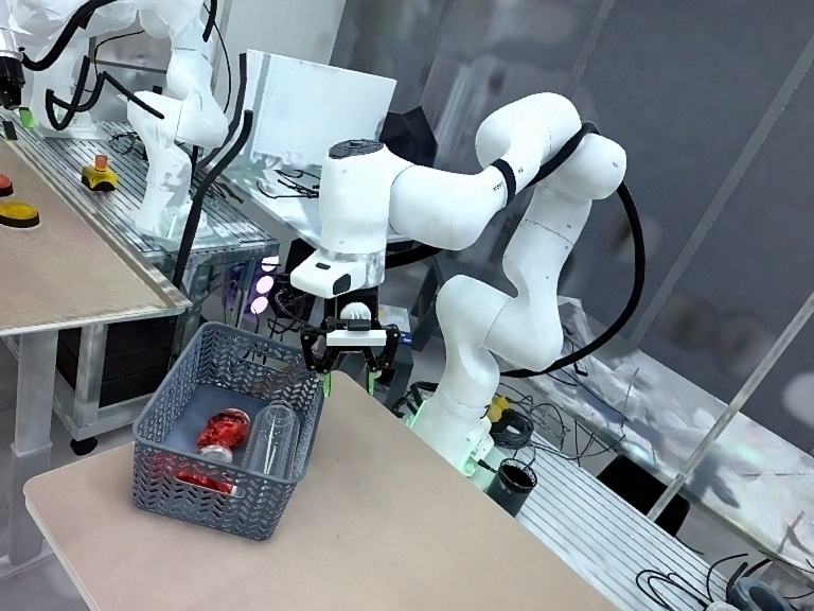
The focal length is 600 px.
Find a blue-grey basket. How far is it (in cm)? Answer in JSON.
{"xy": [205, 407], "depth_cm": 100.8}
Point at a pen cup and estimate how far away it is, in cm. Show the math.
Position in the image: (505, 492)
Opposite edges: (495, 475), (528, 496)
Size in the image = sqrt((528 - 495)^2 + (496 - 475)^2) = 39 px
True size: about 7.7 cm
Depth = focal length * true size / size in the image = 600 * 7.7 / 39 = 118.5 cm
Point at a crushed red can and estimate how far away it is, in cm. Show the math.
Position in the image: (219, 432)
Opposite edges: (206, 425), (241, 444)
Size in the image = sqrt((241 - 206)^2 + (444 - 425)^2) = 40 px
True size: about 6.3 cm
Depth = focal length * true size / size in the image = 600 * 6.3 / 40 = 94.5 cm
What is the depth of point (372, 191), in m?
0.72
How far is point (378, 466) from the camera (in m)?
1.03
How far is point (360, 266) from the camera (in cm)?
75.1
